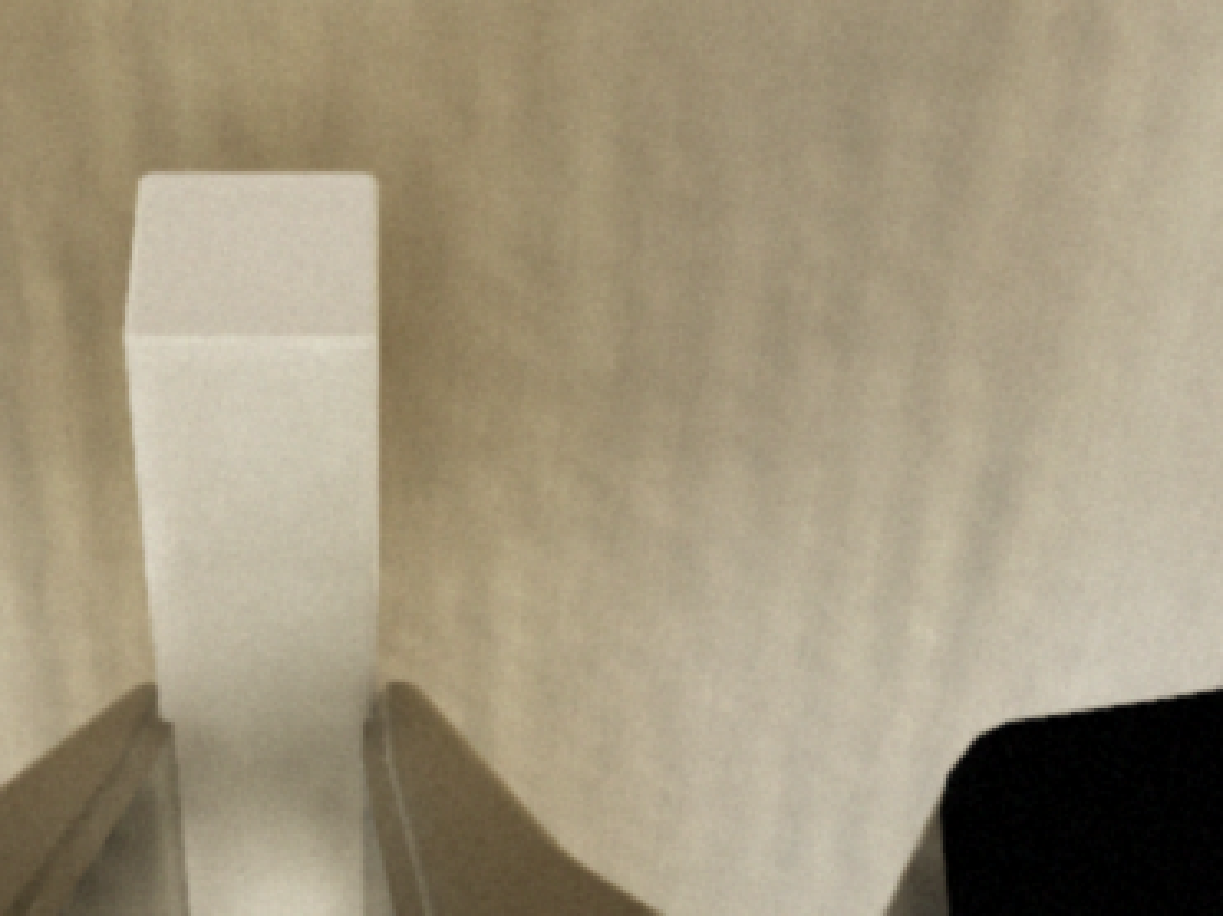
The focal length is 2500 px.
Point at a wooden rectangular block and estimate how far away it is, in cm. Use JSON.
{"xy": [255, 696], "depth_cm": 11.3}
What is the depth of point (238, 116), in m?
0.13
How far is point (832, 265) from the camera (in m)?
0.13
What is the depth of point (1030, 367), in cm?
13.9
